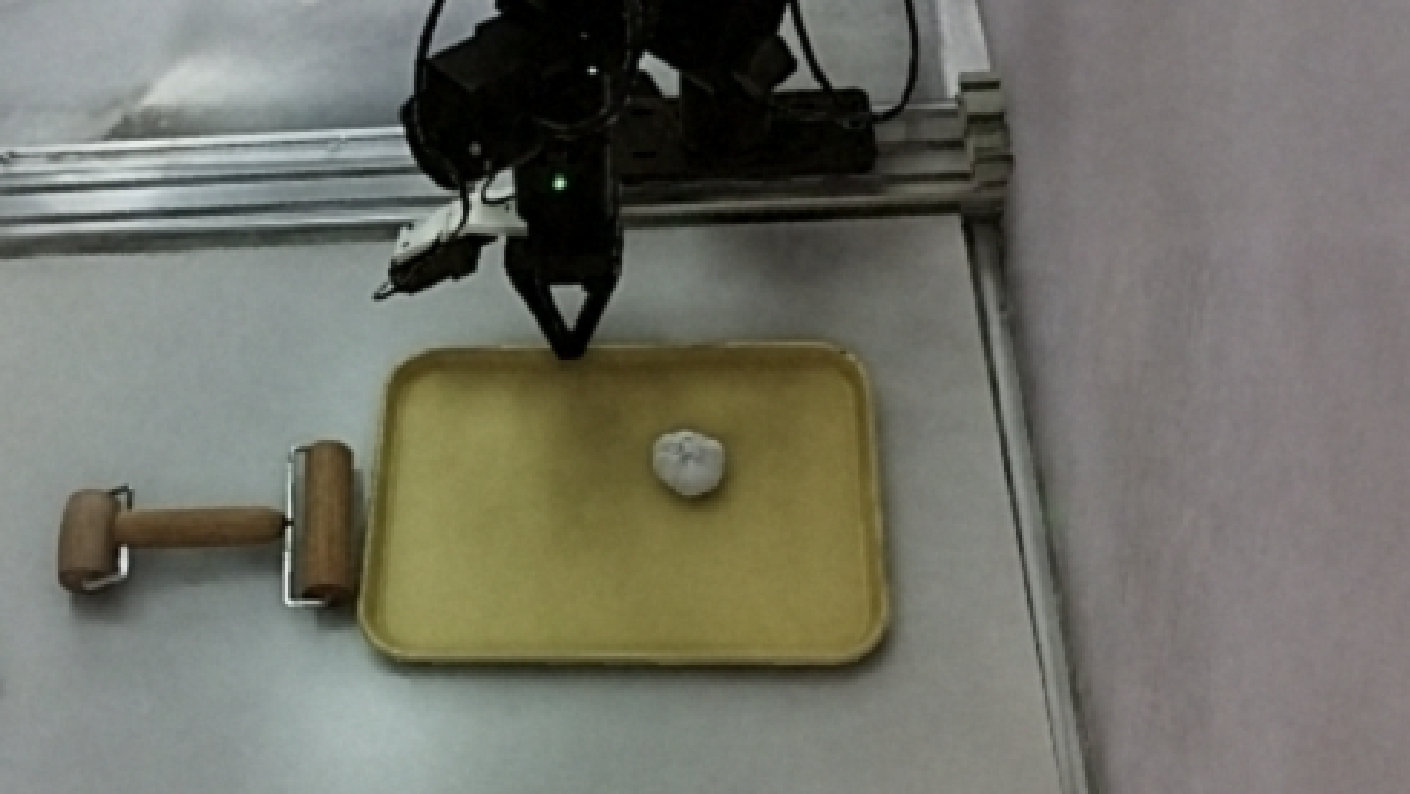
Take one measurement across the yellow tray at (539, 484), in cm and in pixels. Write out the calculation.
True span ≈ 30.9 cm
Edge pixels: (369, 503), (880, 503)
Span in pixels = 880 - 369 = 511 px
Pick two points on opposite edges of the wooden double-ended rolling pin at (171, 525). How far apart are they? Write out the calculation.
True span ≈ 17.6 cm
Edge pixels: (60, 525), (353, 525)
Span in pixels = 353 - 60 = 293 px
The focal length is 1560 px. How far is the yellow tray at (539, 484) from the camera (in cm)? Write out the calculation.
Depth = focal length · true span / span in pixels = 1560 · 30.9 / 511 = 94.3 cm
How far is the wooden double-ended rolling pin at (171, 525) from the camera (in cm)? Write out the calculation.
Depth = focal length · true span / span in pixels = 1560 · 17.6 / 293 = 93.7 cm
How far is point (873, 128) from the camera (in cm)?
105.3
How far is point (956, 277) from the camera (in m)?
1.026
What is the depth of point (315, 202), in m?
1.093
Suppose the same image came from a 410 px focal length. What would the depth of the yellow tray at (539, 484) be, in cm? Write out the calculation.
Depth = focal length · true span / span in pixels = 410 · 30.9 / 511 = 24.8 cm
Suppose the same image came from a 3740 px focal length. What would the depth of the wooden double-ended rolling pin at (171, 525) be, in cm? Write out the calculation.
Depth = focal length · true span / span in pixels = 3740 · 17.6 / 293 = 224.7 cm
